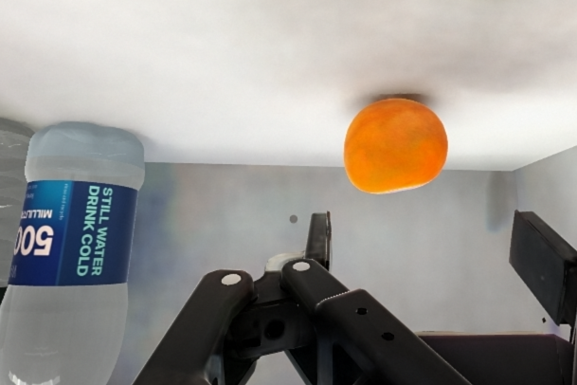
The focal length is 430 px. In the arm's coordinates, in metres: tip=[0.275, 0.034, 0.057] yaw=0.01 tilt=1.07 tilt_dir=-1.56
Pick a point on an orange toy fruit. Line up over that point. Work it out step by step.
Orange toy fruit: at (383, 144)
Where the gripper would land: (410, 57)
Error right in the picture: about -0.009 m
Error up in the picture: about -0.026 m
Picture right, in the arm's axes = (cos(yaw), sin(yaw)) = (cos(0.01), sin(0.01)) = (1.000, 0.010)
Picture up, in the arm's axes = (-sin(yaw), cos(yaw)) = (-0.010, 1.000)
Move = error right * picture right + error up * picture up = -0.009 * (1.000, 0.010) + (-0.026) * (-0.010, 1.000) = (-0.009, -0.026) m
Goal = tip + move = (0.275, 0.034) + (-0.009, -0.026) = (0.266, 0.008) m
Length of the move = sqrt((-0.009)^2 + (-0.026)^2) = 0.028 m
Lined up before moving (within 0.02 m)? 0.028 >= 0.02, so no
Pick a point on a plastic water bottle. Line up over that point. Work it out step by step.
Plastic water bottle: at (60, 284)
Where the gripper would land: (410, 57)
Error right in the picture: about -0.191 m
Error up in the picture: about -0.089 m
Picture right, in the arm's axes = (cos(yaw), sin(yaw)) = (cos(0.01), sin(0.01)) = (1.000, 0.010)
Picture up, in the arm's axes = (-sin(yaw), cos(yaw)) = (-0.010, 1.000)
Move = error right * picture right + error up * picture up = -0.191 * (1.000, 0.010) + (-0.089) * (-0.010, 1.000) = (-0.190, -0.091) m
Goal = tip + move = (0.275, 0.034) + (-0.190, -0.091) = (0.085, -0.057) m
Length of the move = sqrt((-0.190)^2 + (-0.091)^2) = 0.211 m
Lined up before moving (within 0.02 m)? 0.211 >= 0.02, so no
